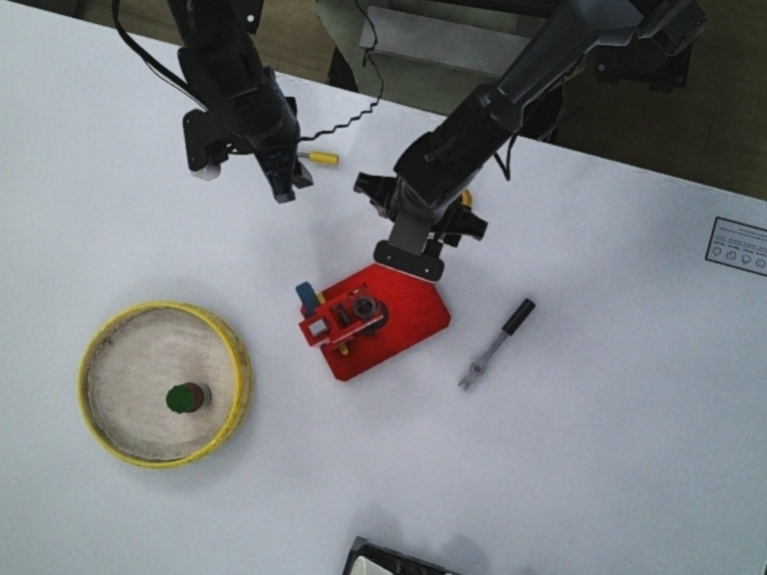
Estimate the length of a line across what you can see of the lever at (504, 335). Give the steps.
Physical size ≈ 13.2 cm
Edge pixels: (467, 380), (532, 302)
Size in the image = √((532 - 467)² + (380 - 302)²) = 102 px
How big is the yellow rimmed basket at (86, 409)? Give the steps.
Physical size ≈ 22.3 cm
Edge pixels: (77, 384), (252, 384)
Size in the image = 252 - 77 = 175 px
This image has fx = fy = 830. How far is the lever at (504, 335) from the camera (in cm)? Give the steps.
Distance = focal length × physical size / size in the image = 830 × 13.2 / 102 = 107.4 cm
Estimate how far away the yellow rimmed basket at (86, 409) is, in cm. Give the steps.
Distance = focal length × physical size / size in the image = 830 × 22.3 / 175 = 105.8 cm
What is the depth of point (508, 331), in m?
1.077
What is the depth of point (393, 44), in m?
1.562
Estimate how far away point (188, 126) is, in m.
0.909
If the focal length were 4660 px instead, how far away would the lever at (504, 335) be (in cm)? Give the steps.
Distance = focal length × physical size / size in the image = 4660 × 13.2 / 102 = 603.1 cm
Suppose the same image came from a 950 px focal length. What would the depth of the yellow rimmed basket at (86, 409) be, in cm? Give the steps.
Distance = focal length × physical size / size in the image = 950 × 22.3 / 175 = 121.1 cm
